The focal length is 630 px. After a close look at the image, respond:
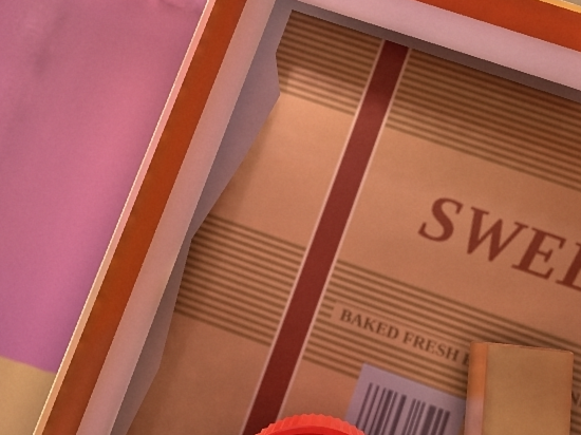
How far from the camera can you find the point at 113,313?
0.431 feet

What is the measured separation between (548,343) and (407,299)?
0.115ft

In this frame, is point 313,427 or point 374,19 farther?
point 374,19

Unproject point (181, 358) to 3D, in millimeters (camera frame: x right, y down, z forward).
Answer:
(-26, 34, 151)

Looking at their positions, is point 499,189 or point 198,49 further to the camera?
point 499,189

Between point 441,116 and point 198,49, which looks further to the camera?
point 441,116

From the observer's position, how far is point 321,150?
0.518ft

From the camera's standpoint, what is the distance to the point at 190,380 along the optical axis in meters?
0.150

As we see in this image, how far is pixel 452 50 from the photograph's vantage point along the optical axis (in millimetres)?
161

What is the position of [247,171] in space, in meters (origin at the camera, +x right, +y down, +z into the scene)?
(-0.011, -0.011, 0.158)

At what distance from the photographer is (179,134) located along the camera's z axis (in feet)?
0.441

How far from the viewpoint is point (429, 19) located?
15.0cm

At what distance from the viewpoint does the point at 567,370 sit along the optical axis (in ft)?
0.424

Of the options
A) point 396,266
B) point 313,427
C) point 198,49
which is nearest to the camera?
point 313,427

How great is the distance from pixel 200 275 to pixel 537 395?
0.082 metres

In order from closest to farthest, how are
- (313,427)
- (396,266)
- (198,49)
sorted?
(313,427), (198,49), (396,266)

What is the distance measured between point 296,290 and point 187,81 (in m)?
0.056

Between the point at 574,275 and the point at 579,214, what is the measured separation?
0.049 feet

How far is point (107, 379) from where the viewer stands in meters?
0.139

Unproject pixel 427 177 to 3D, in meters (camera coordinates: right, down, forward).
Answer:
(0.034, -0.010, 0.155)

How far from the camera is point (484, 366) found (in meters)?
0.132

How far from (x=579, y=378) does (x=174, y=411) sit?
0.096 meters

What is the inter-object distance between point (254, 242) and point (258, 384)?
34 millimetres
